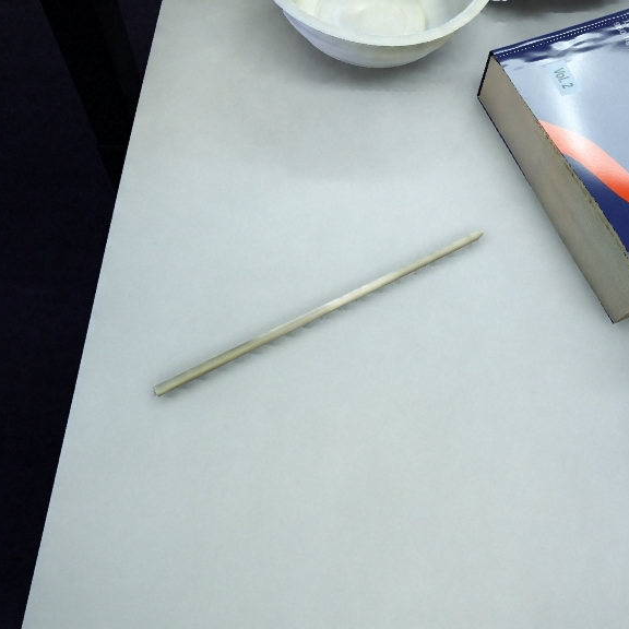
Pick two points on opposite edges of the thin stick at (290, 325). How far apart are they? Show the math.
True size ≈ 21.0 cm
Edge pixels: (155, 392), (482, 231)
Apparent size = √((482 − 155)² + (392 − 231)²) = 364 px
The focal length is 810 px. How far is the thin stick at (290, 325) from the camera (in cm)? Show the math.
Depth = focal length × true size / apparent size = 810 × 21.0 / 364 = 46.7 cm
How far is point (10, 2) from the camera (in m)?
1.536
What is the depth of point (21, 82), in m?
1.454
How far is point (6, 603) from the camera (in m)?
1.070
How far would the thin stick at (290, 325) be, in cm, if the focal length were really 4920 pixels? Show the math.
Depth = focal length × true size / apparent size = 4920 × 21.0 / 364 = 283.8 cm
